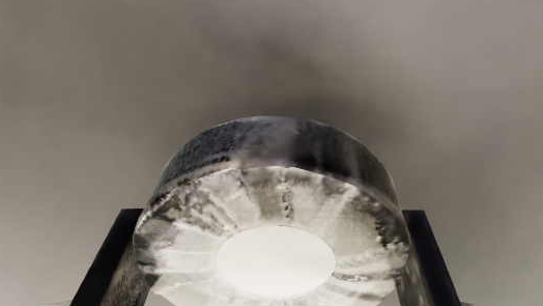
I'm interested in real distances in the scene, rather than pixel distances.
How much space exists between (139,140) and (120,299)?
6.8 centimetres

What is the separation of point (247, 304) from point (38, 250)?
0.460ft

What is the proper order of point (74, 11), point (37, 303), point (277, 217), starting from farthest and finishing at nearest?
point (37, 303) > point (74, 11) > point (277, 217)

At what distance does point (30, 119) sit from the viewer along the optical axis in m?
0.141

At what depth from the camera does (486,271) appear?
0.638ft

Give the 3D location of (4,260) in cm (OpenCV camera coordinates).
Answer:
(-13.5, 5.2, 20.6)

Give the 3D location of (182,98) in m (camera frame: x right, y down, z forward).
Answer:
(-0.031, -0.021, 0.130)

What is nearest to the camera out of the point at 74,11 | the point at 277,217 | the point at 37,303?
the point at 277,217

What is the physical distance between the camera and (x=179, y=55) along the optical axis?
0.118 m

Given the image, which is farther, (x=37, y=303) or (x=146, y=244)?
(x=37, y=303)

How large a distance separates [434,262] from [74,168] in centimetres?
14.1

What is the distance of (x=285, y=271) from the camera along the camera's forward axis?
98 millimetres

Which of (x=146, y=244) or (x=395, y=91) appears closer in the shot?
(x=146, y=244)

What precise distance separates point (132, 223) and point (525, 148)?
5.74 inches

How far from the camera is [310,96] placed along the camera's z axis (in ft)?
0.413

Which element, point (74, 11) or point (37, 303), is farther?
point (37, 303)

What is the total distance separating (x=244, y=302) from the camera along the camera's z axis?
109 mm

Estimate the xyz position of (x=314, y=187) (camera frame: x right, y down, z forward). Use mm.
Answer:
(10, 7, 77)

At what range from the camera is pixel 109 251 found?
94 millimetres

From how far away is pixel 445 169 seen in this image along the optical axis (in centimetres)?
14.6

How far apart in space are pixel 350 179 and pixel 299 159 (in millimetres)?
12

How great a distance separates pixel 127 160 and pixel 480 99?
0.459 ft

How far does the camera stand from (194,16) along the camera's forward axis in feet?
0.356
